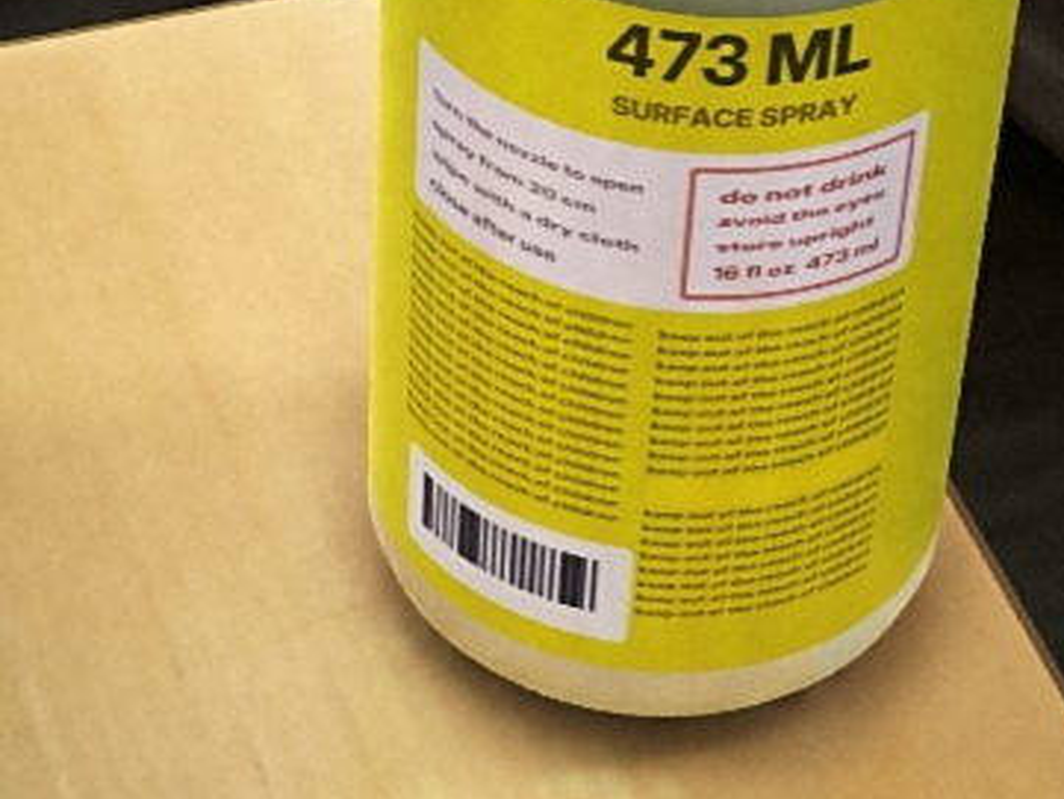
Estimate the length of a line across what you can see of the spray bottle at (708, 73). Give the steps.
Physical size ≈ 6.6 cm
Endpoints: (377, 66), (1007, 81)
Size in pixels = sqrt((1007 - 377)^2 + (81 - 66)^2) = 630 px
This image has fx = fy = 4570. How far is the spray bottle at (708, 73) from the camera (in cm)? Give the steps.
Depth = focal length * physical size / size in pixels = 4570 * 6.6 / 630 = 47.9 cm
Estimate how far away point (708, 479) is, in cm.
48.9
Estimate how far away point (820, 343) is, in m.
0.480
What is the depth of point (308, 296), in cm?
56.9
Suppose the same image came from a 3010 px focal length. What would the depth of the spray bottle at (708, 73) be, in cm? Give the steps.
Depth = focal length * physical size / size in pixels = 3010 * 6.6 / 630 = 31.5 cm
